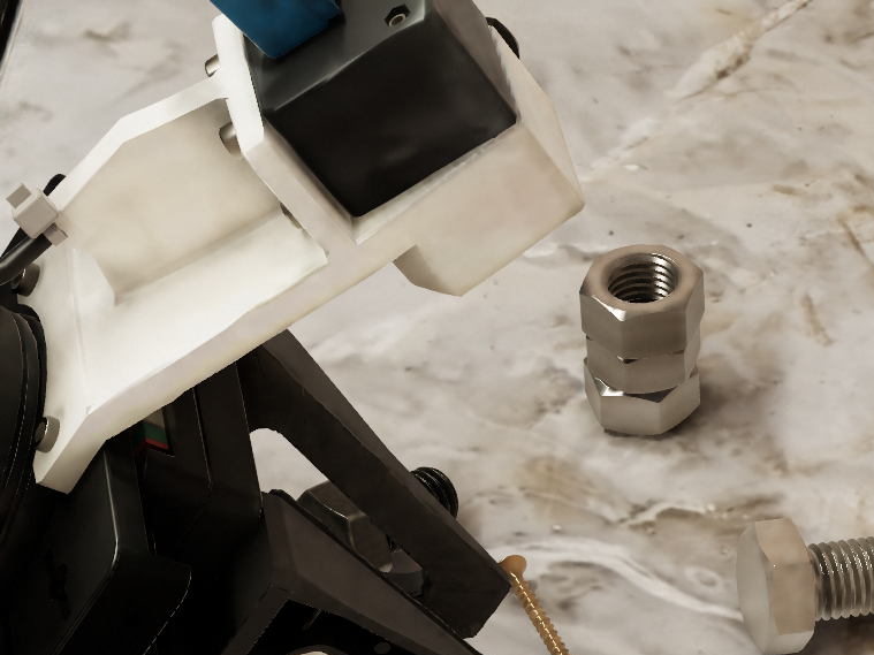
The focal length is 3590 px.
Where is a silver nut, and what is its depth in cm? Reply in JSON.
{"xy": [663, 329], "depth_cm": 73.8}
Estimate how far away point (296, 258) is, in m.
0.537
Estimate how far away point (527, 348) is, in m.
0.783
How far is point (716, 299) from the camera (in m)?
0.793
